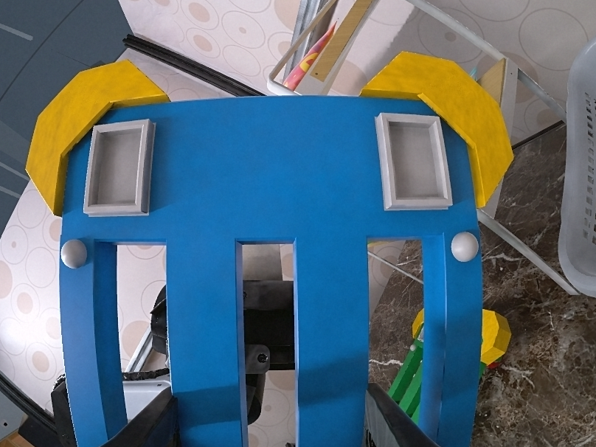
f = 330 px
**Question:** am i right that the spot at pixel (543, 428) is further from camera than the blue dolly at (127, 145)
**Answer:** yes

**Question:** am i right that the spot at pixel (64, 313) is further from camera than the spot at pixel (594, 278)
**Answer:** no

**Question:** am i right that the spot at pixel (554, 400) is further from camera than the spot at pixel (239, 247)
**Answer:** yes

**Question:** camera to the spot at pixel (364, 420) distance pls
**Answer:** 82mm

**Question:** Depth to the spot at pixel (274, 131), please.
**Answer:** 92mm

